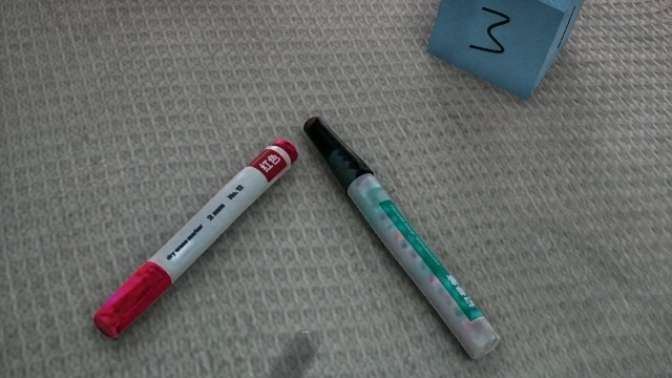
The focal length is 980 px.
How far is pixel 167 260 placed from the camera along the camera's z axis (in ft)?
1.521

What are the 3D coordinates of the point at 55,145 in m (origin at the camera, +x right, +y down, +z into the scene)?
(-0.148, -0.023, 0.518)

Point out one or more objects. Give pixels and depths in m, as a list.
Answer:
- clear thin tube (302, 343): 0.447 m

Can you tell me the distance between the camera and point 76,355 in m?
0.442

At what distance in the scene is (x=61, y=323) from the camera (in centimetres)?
45.1

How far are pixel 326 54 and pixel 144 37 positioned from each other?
0.108 metres

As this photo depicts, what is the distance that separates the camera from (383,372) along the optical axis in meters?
0.460

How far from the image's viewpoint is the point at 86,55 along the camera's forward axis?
1.849 feet

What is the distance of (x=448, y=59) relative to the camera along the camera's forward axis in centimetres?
60.2

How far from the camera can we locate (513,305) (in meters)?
0.495

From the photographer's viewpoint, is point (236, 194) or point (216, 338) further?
point (236, 194)

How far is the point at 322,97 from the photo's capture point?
57.0cm

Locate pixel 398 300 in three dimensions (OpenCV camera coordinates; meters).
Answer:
(0.031, 0.055, 0.487)

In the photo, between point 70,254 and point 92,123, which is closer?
point 70,254

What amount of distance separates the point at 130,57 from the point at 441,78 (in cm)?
18.5

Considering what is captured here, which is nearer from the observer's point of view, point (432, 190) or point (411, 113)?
point (432, 190)

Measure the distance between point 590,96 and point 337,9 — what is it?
16.6 centimetres

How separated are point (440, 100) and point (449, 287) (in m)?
0.147
